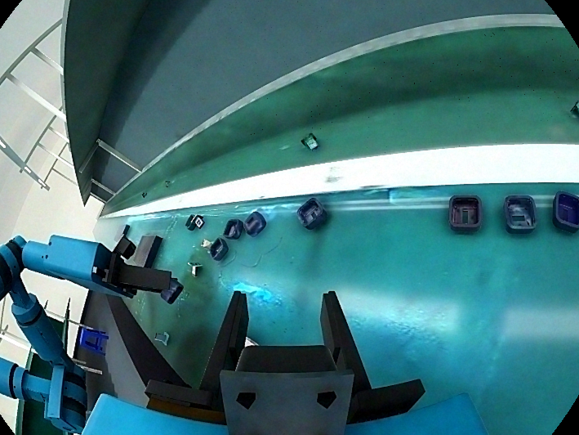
1. Depth reading at the black block near (143, 257)? No need to be exact.
That's 56 cm.
2. Is the black cap near (464, 199) nearer the camera than the dark cap near (165, 296), or is it the reverse?
The black cap is nearer the lens.
3. Which sits further from the lens, the white rail near (496, 170) or point (253, 411)?
The white rail near (496, 170) is farther.
4. how far apart the dark square housing near (517, 206) and point (206, 280)
No need to be exact.
Looks like 42 cm.
5. what is distance of the dark square housing near (517, 206) to the camera
No need to be exact.
That's 14 cm.
